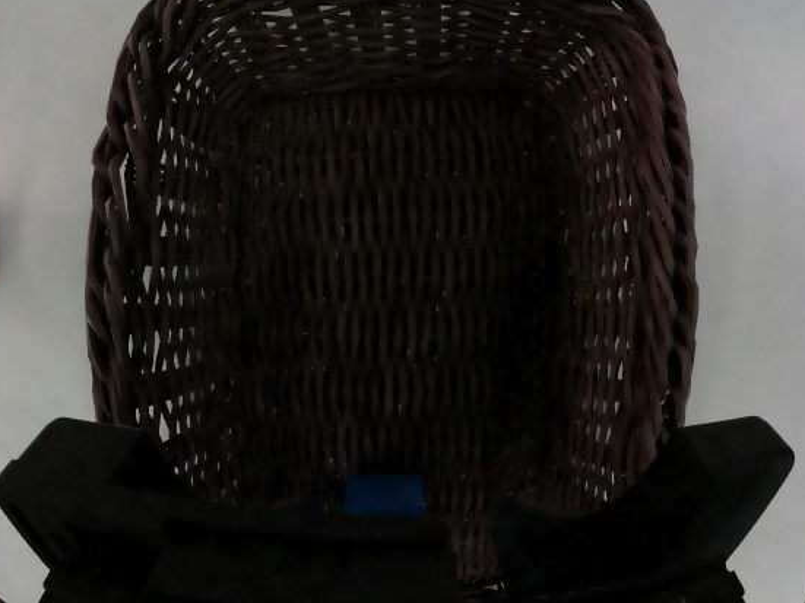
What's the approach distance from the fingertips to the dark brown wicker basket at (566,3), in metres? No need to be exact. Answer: 0.05 m.
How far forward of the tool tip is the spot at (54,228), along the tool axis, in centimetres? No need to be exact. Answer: 8 cm.
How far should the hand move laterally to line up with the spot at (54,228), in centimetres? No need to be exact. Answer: Left: 19 cm.
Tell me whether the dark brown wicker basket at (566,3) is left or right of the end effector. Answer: Right.
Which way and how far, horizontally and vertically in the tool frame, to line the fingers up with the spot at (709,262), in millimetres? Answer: Right: 159 mm / up: 73 mm.
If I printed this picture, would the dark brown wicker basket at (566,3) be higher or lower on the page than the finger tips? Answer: Higher.
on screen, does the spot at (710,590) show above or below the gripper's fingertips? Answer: Below.
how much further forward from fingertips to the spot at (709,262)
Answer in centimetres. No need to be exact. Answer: 7 cm.
